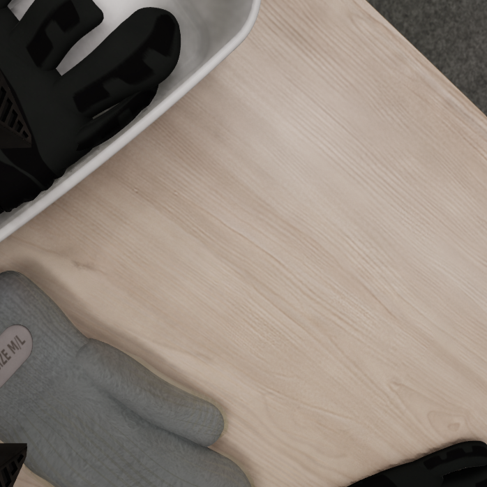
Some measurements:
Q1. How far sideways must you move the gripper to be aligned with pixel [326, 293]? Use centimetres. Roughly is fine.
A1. right: 14

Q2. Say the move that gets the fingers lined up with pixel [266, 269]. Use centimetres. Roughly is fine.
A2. right: 10, up: 1

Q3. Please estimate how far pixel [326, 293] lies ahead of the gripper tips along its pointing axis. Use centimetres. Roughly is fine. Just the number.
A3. 14

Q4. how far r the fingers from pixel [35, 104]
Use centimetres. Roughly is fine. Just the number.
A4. 12

